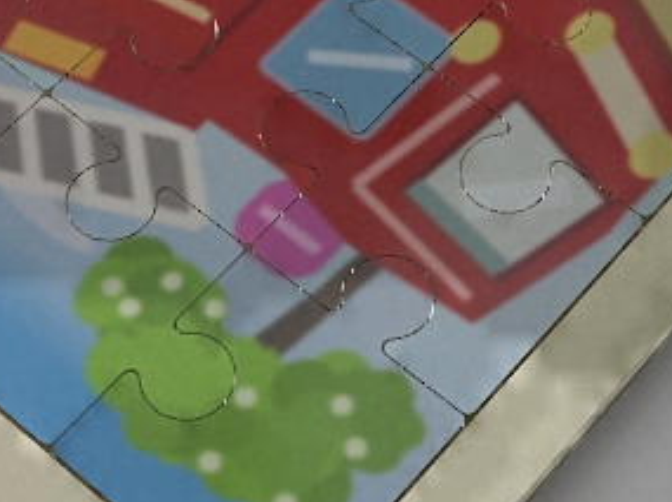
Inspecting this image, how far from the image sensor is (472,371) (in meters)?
0.214

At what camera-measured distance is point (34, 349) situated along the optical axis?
21.5 centimetres

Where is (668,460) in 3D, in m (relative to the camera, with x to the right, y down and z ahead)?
(0.034, 0.021, 0.215)

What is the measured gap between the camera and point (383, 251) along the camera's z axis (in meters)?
0.220

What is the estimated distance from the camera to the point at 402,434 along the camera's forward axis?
0.210 metres

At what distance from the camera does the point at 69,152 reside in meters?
0.226

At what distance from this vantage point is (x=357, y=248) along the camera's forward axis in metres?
0.221

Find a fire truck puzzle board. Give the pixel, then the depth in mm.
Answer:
[651, 312], 217 mm

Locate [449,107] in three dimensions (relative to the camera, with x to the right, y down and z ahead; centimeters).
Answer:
(1.2, -1.6, 22.9)

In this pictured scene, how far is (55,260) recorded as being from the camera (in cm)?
22.0

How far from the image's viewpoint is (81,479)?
21.0 centimetres

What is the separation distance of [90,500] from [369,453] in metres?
0.028

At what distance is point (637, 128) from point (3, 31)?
0.235ft
